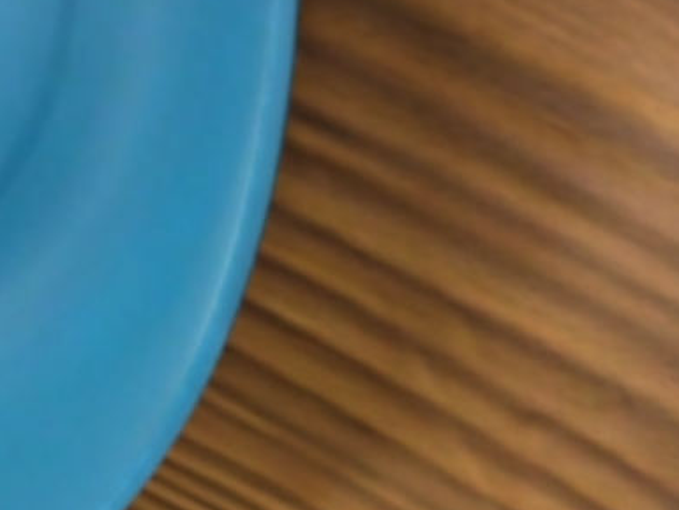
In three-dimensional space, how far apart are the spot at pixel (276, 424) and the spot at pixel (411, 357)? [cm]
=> Around 2.5 cm.
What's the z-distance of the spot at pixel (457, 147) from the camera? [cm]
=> About 13.3 cm from the camera.
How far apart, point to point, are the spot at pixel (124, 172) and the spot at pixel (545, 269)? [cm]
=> Somewhere around 5.9 cm.
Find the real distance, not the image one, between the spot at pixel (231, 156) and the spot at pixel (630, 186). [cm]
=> They're about 5.0 cm apart.
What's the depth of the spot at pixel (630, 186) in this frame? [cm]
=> Around 13.0 cm.
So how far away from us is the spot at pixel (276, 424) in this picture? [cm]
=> Roughly 15.5 cm.
